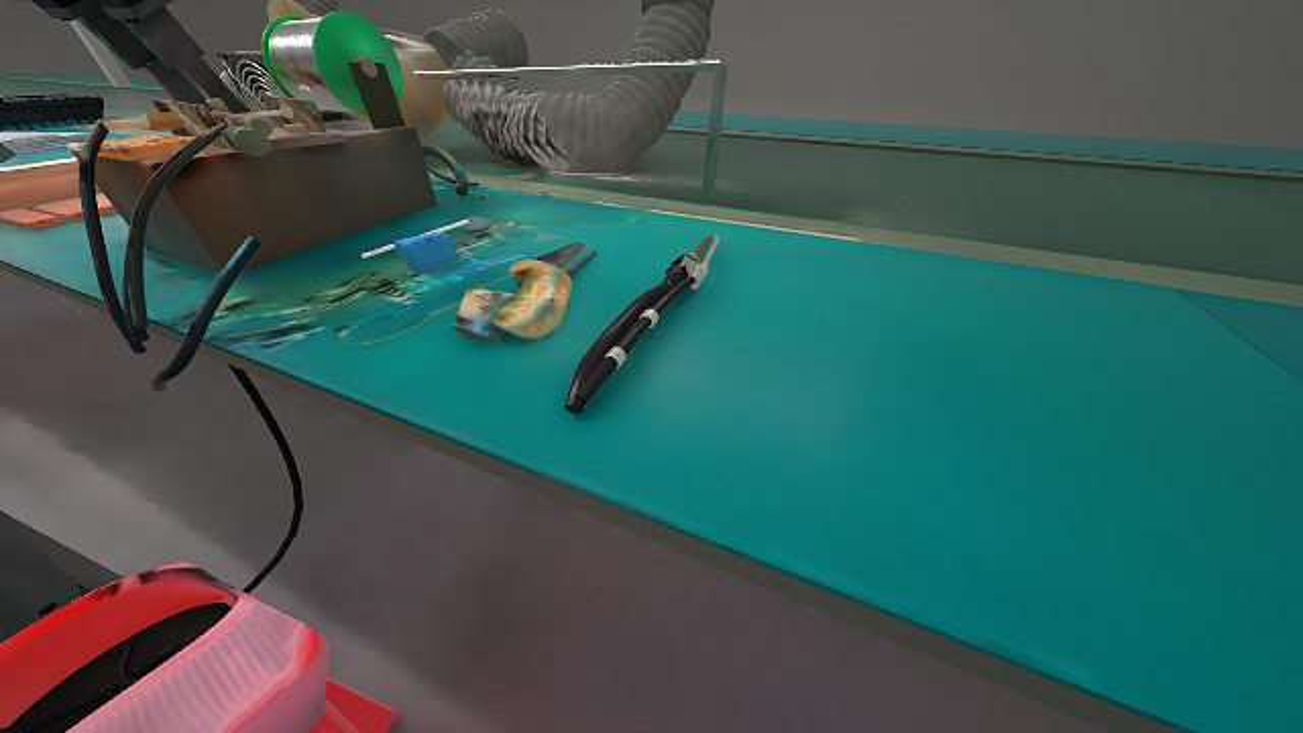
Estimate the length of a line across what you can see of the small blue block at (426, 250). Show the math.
Actual size ≈ 3.5 cm
Edges: (403, 260), (451, 240)
Size in pixels = sqrt((451 - 403)^2 + (260 - 240)^2) = 52 px
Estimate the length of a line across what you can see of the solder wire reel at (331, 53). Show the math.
Actual size ≈ 7.6 cm
Edges: (331, 12), (331, 113)
Size in pixels = 113 - 12 = 101 px
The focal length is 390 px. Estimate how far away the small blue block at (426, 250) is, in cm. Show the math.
Distance from the camera = focal length * actual size / size in pixels = 390 * 3.5 / 52 = 26.2 cm
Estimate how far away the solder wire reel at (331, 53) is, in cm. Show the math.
Distance from the camera = focal length * actual size / size in pixels = 390 * 7.6 / 101 = 29.3 cm
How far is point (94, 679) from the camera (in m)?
0.275
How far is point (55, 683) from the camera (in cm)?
27.4
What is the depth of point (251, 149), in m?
0.236
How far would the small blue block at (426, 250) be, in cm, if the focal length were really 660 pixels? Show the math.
Distance from the camera = focal length * actual size / size in pixels = 660 * 3.5 / 52 = 44.4 cm
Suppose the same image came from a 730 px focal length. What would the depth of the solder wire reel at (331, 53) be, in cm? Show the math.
Distance from the camera = focal length * actual size / size in pixels = 730 * 7.6 / 101 = 54.9 cm
